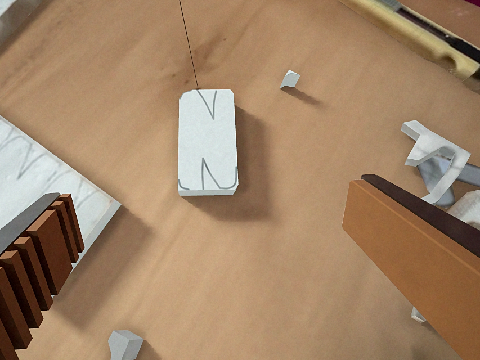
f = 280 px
- Are my finger tips less than 10 cm off from the hooked foam offcut at pixel [439, 145]? True or false?
- false
- In the image from the wrist camera, what shift lines the gripper up on the yellow utility knife at pixel [410, 27]? No need to be exact. Tell me briefly.
- 14 cm right and 6 cm up, roughly.
- Along the approach direction, how far is the yellow utility knife at pixel [410, 27] past the fingertips? No need to be exact. Tell me briefly.
- 14 cm or so.
- How far am I from the small grey foam scrap at pixel [129, 341], measured at the fingertips? No need to be exact. Tell me briefly.
- About 10 cm.
- Project the fingertip-to-pixel [89, 210] vector onto the approach axis: how long is it? No need to be exact. Tell me briefly.
- Roughly 7 cm.
